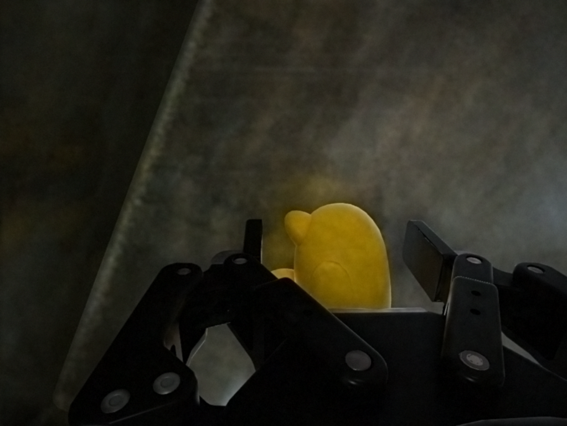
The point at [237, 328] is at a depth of 11.9 centimetres.
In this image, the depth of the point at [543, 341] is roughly 11.6 centimetres.
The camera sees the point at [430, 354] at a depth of 8.3 centimetres.
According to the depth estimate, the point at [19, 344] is 12.4 centimetres from the camera.
